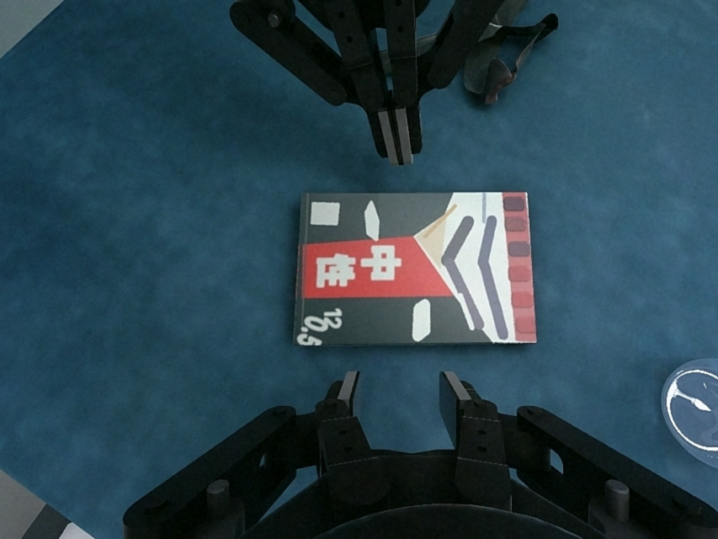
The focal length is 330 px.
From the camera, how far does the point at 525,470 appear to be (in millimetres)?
112

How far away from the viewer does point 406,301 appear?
0.635 feet

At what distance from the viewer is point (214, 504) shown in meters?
0.083

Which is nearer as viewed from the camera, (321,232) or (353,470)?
(353,470)

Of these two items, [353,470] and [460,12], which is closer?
[353,470]

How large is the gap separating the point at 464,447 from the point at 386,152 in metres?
0.163

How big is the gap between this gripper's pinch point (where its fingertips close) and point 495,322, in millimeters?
71

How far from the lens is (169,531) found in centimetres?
7.6

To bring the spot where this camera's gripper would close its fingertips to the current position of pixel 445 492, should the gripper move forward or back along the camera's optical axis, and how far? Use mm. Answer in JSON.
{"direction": "back", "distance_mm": 85}

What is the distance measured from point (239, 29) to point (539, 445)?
0.687ft

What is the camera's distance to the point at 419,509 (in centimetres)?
4.2

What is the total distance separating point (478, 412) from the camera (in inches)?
4.64

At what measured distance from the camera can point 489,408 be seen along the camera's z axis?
121 millimetres

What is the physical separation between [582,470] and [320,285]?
14.9cm

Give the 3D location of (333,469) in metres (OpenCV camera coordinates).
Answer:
(-0.005, 0.047, 0.078)

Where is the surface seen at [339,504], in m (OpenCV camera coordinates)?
(-0.004, 0.049, 0.068)

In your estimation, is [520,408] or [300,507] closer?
[300,507]

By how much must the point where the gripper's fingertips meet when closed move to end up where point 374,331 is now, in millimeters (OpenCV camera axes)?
(-12, -27, 26)

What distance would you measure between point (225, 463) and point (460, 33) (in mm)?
181

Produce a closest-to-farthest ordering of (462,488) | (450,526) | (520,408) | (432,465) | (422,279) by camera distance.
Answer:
(450,526), (462,488), (432,465), (520,408), (422,279)

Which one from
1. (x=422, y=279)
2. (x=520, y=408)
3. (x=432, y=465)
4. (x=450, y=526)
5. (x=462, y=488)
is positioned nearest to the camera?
(x=450, y=526)

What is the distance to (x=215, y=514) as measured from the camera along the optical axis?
0.083m

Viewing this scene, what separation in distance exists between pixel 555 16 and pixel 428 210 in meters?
0.189

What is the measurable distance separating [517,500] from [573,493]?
1.30 inches

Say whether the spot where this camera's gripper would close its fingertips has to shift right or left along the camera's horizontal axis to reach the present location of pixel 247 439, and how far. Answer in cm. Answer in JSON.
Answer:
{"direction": "left", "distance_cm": 5.7}

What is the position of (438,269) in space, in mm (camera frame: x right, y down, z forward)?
(49, 0, 196)

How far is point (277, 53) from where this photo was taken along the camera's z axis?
6.14 inches
